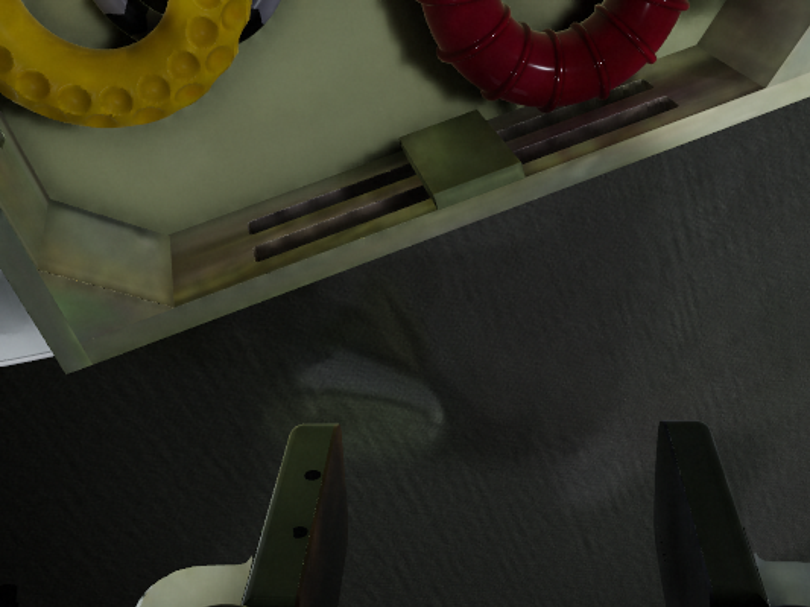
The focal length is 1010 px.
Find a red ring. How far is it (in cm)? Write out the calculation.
Position in the image: (631, 31)
Edge pixels: (437, 57), (656, 57)
Apparent size = 656 − 437 = 219 px
Actual size ≈ 7.3 cm
Distance from the camera = focal length × actual size ÷ apparent size = 1010 × 7.3 ÷ 219 = 33.7 cm
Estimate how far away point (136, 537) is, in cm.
171.9
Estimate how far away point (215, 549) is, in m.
1.780
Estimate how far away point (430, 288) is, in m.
1.637
